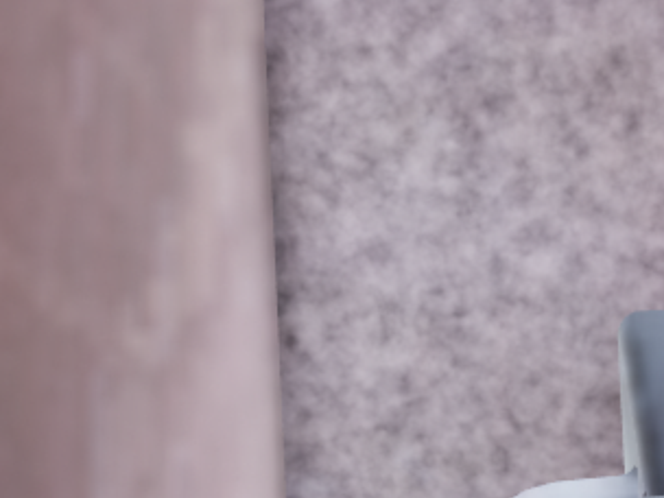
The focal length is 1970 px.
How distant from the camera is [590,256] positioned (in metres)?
0.214

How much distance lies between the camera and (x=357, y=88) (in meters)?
0.212

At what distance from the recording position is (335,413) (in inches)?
8.83

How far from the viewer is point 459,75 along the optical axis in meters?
0.210

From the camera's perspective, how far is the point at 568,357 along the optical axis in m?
0.218

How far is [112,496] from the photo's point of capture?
0.526 feet

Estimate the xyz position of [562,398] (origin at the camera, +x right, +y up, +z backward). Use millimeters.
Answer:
(26, -17, -219)

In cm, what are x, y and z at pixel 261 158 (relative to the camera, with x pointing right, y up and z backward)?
(-0.8, 1.0, -21.3)

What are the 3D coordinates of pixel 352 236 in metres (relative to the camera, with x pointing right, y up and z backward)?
(0.002, 0.001, -0.217)

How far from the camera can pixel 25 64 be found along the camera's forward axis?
0.452 ft

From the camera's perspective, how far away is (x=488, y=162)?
0.697 feet

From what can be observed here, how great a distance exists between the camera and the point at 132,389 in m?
0.165
